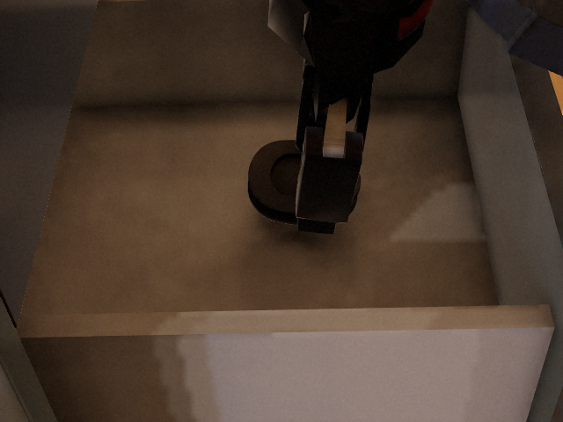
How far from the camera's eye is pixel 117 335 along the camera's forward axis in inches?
15.10

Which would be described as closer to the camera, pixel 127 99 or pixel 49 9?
pixel 49 9

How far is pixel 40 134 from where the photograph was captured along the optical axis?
1.240ft

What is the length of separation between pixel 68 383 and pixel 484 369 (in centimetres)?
19.0

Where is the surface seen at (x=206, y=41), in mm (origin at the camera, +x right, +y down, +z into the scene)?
(-49, -110, 580)

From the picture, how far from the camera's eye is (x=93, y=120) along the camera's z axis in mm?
612

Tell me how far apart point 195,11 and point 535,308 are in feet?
0.97

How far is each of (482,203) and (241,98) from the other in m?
0.18

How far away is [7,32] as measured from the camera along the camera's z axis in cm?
34.0

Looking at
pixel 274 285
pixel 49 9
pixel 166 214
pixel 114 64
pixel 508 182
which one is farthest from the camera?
pixel 114 64

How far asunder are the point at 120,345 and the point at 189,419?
68 millimetres

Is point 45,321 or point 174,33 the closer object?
point 45,321

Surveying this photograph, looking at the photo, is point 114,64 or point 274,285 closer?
point 274,285

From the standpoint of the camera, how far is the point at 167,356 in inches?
15.54

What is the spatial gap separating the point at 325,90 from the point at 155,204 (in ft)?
0.61

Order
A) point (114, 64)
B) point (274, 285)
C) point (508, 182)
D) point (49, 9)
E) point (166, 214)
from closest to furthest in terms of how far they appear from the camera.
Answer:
point (49, 9) < point (508, 182) < point (274, 285) < point (166, 214) < point (114, 64)

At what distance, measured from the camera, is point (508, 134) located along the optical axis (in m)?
0.46

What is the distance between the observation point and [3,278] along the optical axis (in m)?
0.33

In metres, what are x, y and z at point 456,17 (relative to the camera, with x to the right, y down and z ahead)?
(0.111, -0.123, 0.564)

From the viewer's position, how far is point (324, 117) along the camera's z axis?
1.384ft

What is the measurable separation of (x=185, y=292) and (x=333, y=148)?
0.505ft

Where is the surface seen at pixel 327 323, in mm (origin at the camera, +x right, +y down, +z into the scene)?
(20, 49, 383)

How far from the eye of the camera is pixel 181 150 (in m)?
0.59
